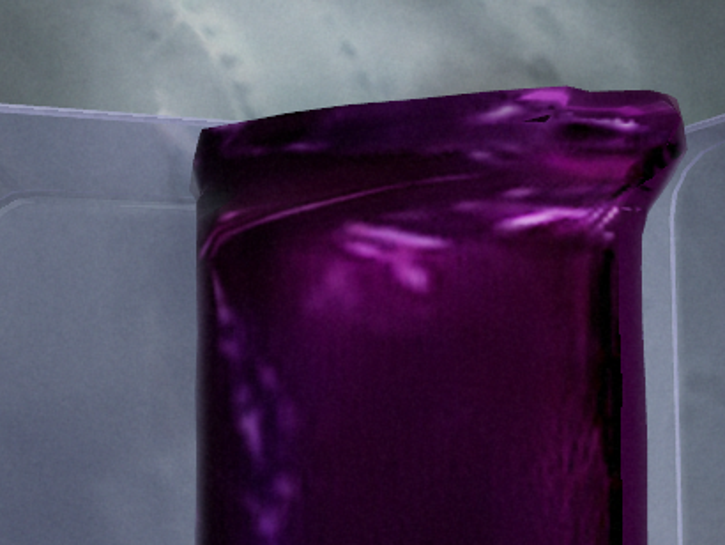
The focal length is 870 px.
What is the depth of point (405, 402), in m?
0.086
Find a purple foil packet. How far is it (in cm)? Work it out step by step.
Position in the image: (450, 384)
Edge pixels: (194, 396), (645, 396)
Size in the image = 645 - 194 = 451 px
Real size ~ 4.7 cm
Distance = focal length * real size / size in the image = 870 * 4.7 / 451 = 9.1 cm
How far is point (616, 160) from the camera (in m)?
0.093
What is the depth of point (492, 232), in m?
0.087
